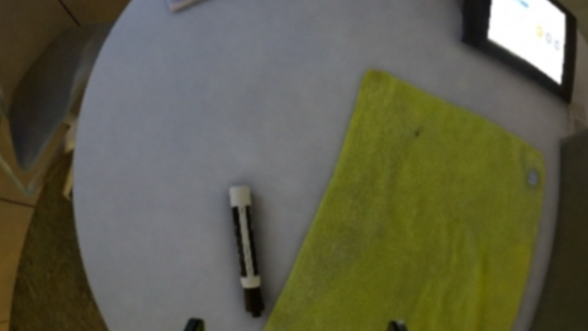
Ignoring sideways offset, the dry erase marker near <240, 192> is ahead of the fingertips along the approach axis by 12.0 cm.
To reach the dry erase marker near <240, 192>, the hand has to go left.
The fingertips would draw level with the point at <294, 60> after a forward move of 20.6 cm.
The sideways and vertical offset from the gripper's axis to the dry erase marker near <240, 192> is 5.2 cm left and 3.0 cm up.
